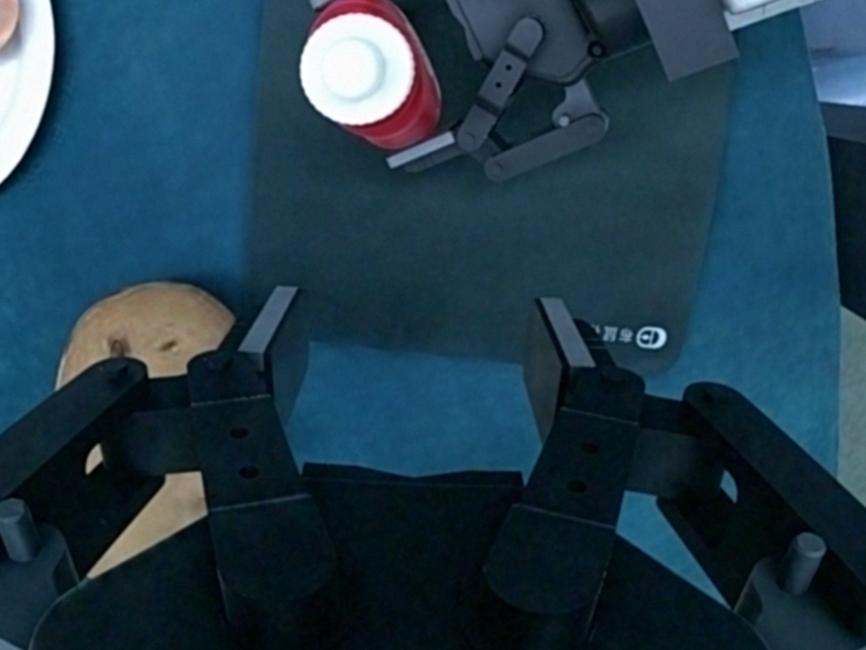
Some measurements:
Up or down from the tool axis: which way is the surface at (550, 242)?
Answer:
Down
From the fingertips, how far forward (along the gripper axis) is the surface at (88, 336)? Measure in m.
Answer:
0.163 m
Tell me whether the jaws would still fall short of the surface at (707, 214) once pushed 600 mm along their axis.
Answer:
No
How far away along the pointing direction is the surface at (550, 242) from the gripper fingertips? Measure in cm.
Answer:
24.8 cm
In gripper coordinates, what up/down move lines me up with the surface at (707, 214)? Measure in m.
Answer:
Down by 0.034 m
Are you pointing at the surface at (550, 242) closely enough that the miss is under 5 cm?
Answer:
No
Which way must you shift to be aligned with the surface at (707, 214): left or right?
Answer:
Right
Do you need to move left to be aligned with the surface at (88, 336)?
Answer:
Yes
